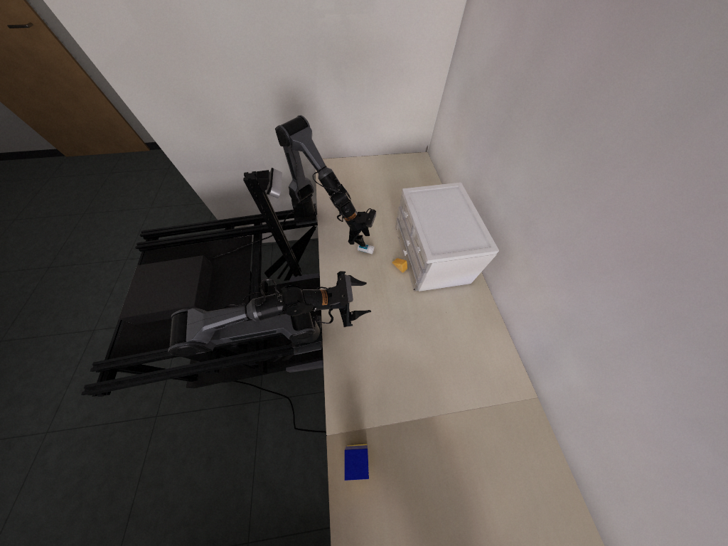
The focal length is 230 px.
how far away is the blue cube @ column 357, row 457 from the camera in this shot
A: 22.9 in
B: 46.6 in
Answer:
A
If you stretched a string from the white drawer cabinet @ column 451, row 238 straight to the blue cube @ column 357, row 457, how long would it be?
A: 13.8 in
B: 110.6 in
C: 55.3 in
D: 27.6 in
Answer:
D
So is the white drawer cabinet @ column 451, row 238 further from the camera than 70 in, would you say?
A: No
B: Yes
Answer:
A
